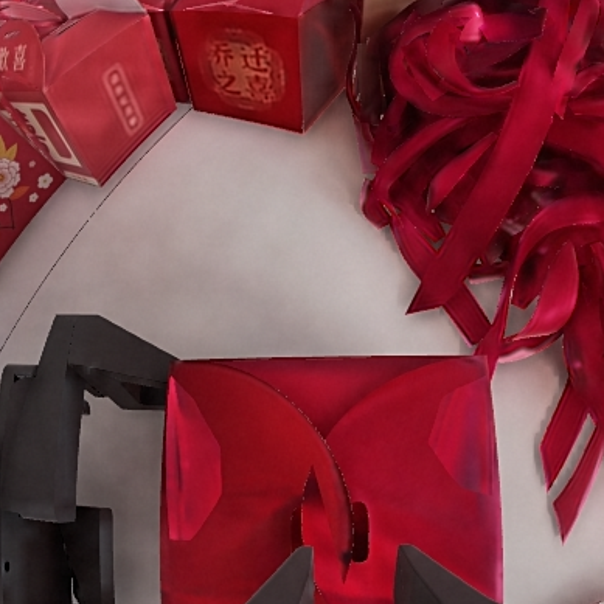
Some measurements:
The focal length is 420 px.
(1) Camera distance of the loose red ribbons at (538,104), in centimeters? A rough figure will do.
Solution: 16 cm
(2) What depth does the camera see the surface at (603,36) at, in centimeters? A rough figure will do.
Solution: 16 cm
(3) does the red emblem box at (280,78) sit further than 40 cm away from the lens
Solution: No
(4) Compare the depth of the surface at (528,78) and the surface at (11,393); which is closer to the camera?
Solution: The surface at (11,393)
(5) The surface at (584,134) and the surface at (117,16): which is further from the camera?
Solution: The surface at (117,16)
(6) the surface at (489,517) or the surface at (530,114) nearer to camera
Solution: The surface at (489,517)
